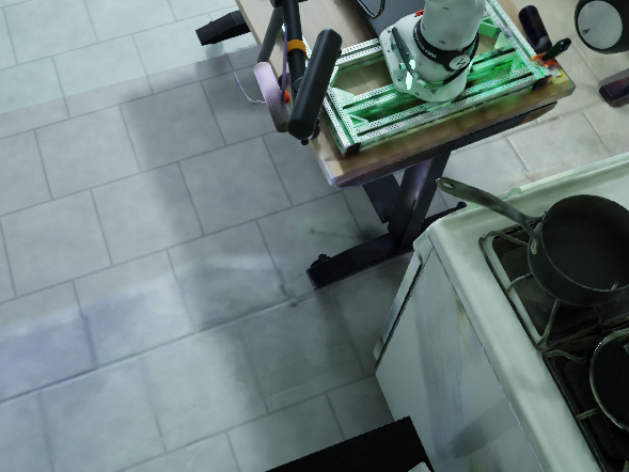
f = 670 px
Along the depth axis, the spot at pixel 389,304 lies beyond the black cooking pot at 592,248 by 3.1 ft.
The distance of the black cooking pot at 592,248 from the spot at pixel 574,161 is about 4.3 ft.
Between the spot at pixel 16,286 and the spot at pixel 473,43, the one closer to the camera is the spot at pixel 473,43.
